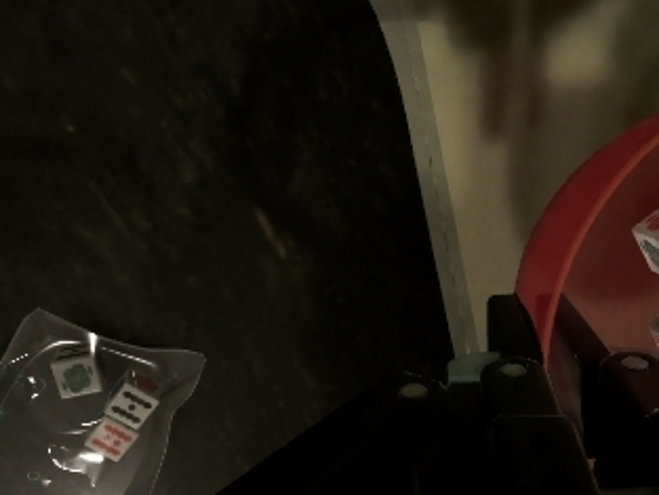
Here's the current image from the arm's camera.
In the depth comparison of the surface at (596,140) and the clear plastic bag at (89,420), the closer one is the surface at (596,140).
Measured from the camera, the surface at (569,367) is 13.7 cm away.
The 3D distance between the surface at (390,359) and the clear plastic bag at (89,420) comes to 12.7 cm.
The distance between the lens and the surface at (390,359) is 31.5 cm.
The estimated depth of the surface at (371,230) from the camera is 29.6 cm.
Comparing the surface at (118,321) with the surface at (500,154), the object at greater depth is the surface at (118,321).
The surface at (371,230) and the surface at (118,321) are 10.9 cm apart.
